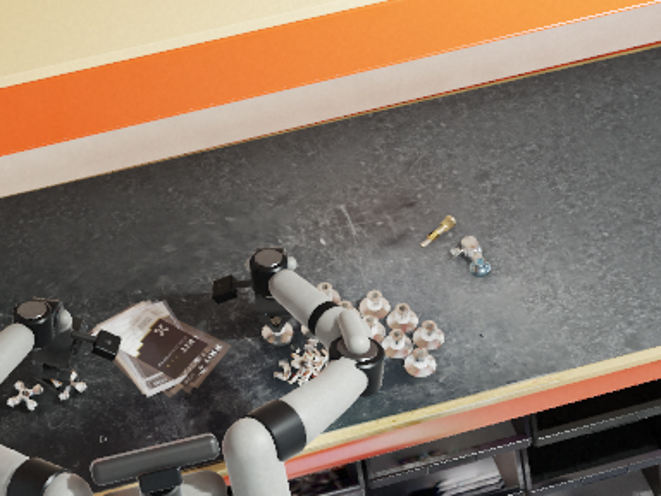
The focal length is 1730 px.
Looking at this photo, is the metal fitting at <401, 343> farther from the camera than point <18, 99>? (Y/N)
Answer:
Y.
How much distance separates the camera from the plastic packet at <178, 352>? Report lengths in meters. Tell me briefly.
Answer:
The plastic packet at <178, 352> sits about 3.10 metres away.
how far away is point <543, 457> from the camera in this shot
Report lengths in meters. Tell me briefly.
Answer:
Close to 3.52 metres.
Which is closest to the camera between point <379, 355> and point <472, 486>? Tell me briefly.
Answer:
Looks like point <379, 355>.
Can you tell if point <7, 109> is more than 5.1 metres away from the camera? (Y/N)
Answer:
N.
